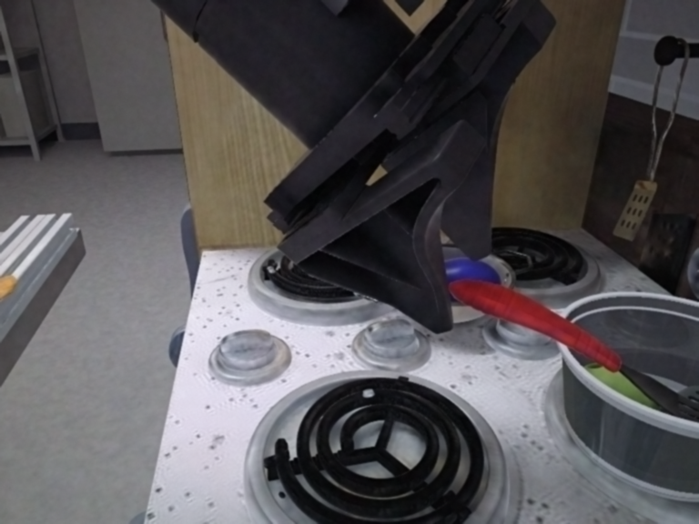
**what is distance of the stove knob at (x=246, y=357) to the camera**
34.8 cm

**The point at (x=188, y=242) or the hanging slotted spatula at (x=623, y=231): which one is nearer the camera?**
The hanging slotted spatula at (x=623, y=231)

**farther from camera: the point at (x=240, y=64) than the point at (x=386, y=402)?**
No

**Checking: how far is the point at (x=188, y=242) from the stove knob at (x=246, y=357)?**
25.7 cm

